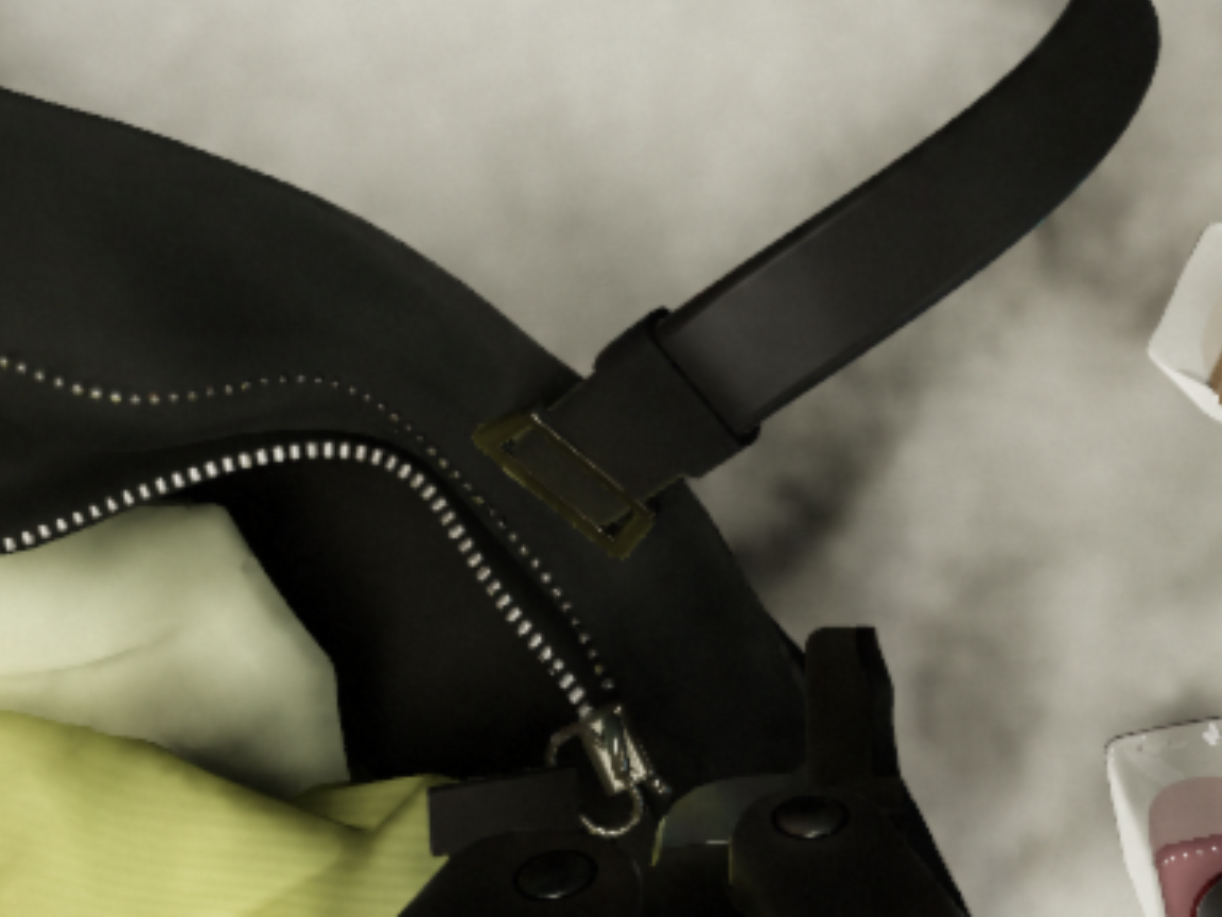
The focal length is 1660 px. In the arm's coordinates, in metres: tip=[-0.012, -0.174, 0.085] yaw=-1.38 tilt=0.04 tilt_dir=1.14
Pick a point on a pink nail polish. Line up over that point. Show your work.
Pink nail polish: at (1185, 816)
Going straight down, the gripper lands at: (969, 407)
Offset right in the image: about 0.033 m
Offset up in the image: about -0.060 m
Image right, in the arm's axes = (cos(yaw), sin(yaw)) = (cos(-1.38), sin(-1.38)) = (0.190, -0.982)
Image up, in the arm's axes = (-sin(yaw), cos(yaw)) = (0.982, 0.190)
Move = offset right * image right + offset up * image up = 0.033 * (0.190, -0.982) + (-0.060) * (0.982, 0.190) = (-0.053, -0.044) m
Target = tip + move = (-0.012, -0.174) + (-0.053, -0.044) = (-0.065, -0.218) m
Distance to move = sqrt((-0.053)^2 + (-0.044)^2) = 0.069 m
Lined up before moving (within 0.02 m)? 0.069 >= 0.02, so no
